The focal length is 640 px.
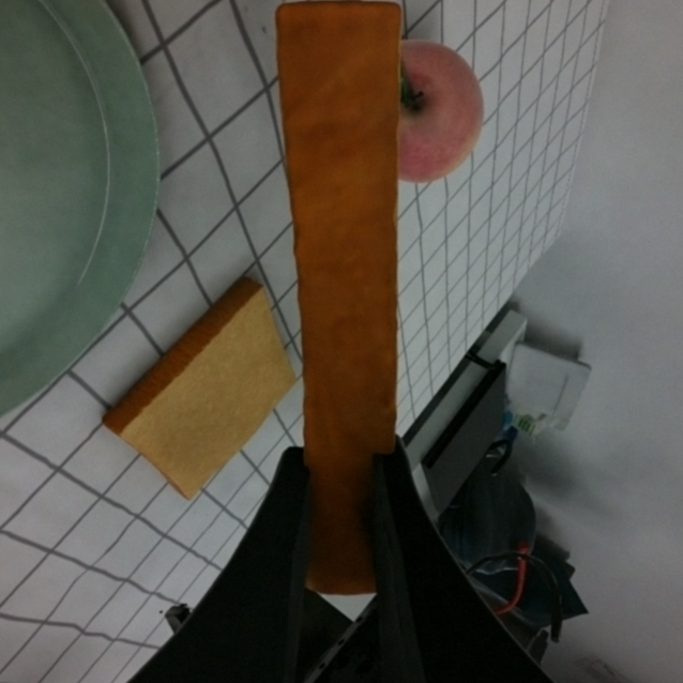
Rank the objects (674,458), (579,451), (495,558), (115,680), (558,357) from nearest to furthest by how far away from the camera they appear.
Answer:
(495,558) < (115,680) < (558,357) < (674,458) < (579,451)

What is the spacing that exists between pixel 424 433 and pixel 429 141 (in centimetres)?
78.9

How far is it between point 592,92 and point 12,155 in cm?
71.3

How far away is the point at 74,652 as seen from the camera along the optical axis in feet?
1.42

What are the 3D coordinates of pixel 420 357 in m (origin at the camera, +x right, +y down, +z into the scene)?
(0.088, 0.017, 0.708)

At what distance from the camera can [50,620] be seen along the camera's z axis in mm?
393

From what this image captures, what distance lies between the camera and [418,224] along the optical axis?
0.54 metres

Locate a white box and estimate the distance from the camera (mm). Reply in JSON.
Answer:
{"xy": [546, 373], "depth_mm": 1203}

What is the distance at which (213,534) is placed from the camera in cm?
51.3

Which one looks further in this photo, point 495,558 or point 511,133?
point 511,133

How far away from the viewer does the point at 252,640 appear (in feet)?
0.28

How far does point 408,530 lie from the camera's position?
0.11 meters

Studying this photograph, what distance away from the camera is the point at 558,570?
189.4 cm

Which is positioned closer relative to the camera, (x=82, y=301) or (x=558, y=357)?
(x=82, y=301)

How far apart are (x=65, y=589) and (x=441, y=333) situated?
0.47 metres

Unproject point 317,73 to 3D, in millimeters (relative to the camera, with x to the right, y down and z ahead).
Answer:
(-3, -38, 91)

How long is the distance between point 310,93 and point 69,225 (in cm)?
20.2

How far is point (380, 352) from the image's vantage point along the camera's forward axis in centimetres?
11.3
